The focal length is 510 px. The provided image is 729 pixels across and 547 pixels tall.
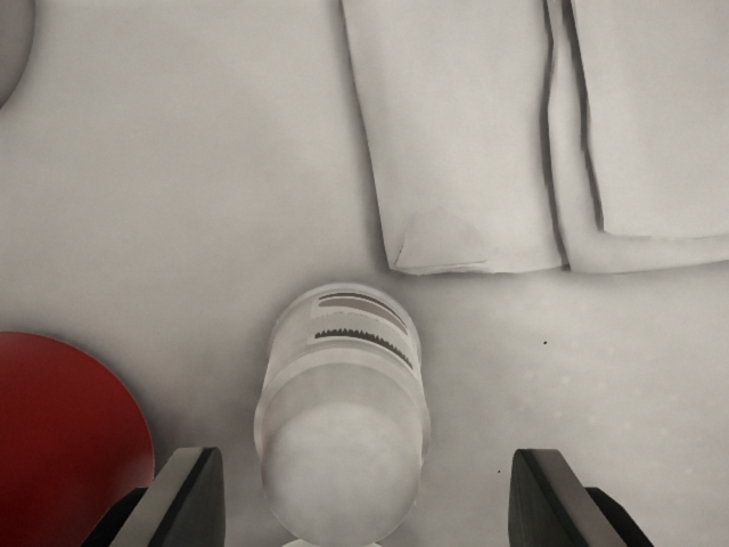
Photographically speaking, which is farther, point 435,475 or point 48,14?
point 435,475

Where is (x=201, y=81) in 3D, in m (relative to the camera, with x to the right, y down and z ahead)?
(-0.046, -0.053, 0.142)

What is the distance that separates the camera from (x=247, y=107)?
14.4cm

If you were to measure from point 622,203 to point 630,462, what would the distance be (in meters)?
0.090

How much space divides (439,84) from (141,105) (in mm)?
83

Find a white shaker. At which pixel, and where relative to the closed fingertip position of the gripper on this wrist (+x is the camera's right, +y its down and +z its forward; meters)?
(325, 414), offset (-0.007, -0.014, -0.006)

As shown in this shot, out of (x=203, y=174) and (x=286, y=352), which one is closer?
(x=286, y=352)

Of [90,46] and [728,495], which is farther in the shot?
[728,495]

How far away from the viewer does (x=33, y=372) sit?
131 millimetres

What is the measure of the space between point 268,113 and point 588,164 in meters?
0.087

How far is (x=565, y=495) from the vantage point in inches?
2.85

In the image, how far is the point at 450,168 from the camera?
0.135 m

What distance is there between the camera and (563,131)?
0.129 metres

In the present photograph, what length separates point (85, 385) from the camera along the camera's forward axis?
140mm

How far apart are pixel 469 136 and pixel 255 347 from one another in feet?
0.288

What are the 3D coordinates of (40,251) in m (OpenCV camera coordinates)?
(-0.096, -0.007, 0.151)

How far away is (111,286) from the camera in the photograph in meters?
0.153

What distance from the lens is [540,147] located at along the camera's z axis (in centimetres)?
13.7
